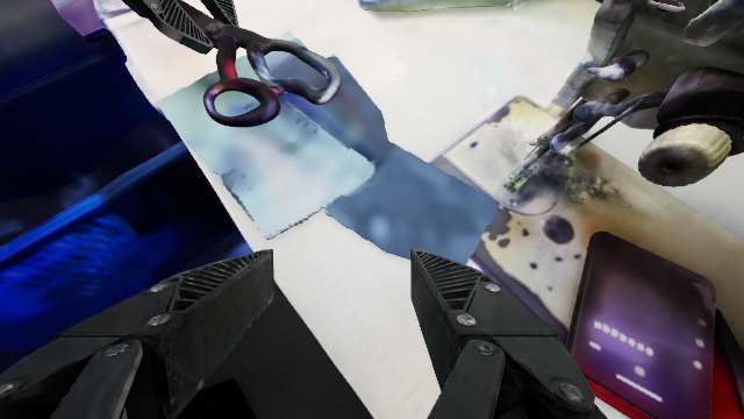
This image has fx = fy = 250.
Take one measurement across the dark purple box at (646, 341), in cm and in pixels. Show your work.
Actual size ≈ 12.3 cm
Edges: (632, 406), (665, 258)
Size in the image = √((665 − 632)² + (406 − 258)²) = 152 px
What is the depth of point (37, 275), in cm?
45.5
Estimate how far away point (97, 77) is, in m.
0.606
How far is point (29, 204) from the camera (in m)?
0.682
